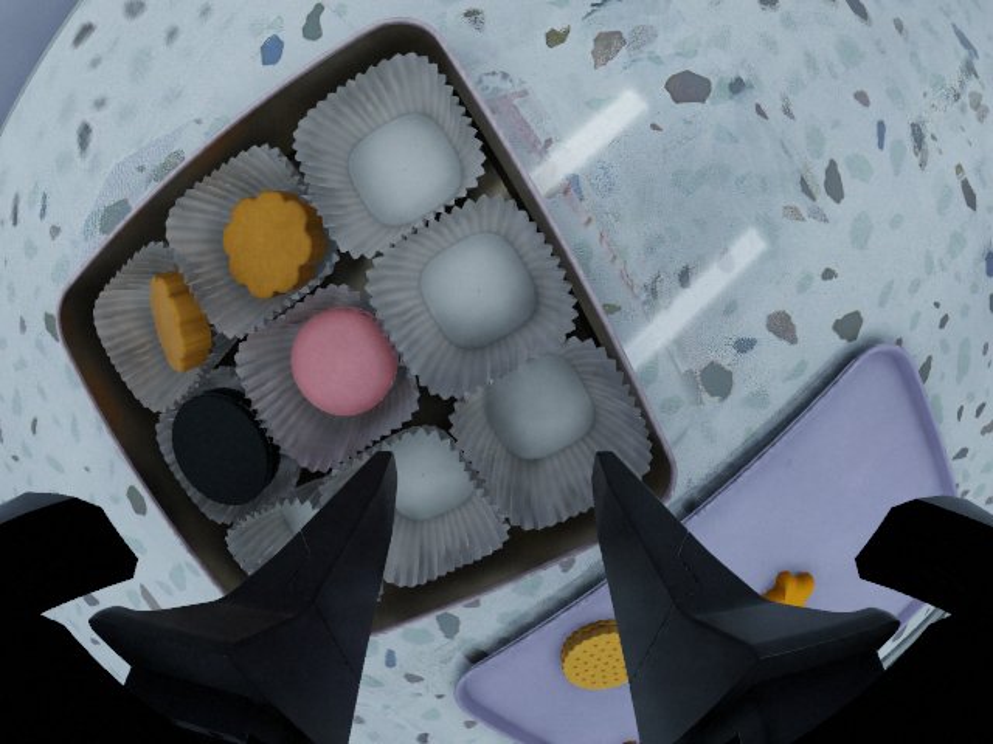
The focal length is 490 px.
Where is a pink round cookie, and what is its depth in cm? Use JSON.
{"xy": [335, 371], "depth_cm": 17.5}
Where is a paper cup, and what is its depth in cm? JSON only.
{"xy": [427, 306], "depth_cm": 18.9}
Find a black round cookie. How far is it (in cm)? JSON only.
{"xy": [207, 422], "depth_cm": 16.3}
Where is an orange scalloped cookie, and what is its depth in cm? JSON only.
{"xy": [273, 228], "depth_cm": 16.4}
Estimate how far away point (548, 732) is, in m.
0.251
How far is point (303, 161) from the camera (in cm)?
14.6
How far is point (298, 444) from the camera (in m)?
0.174
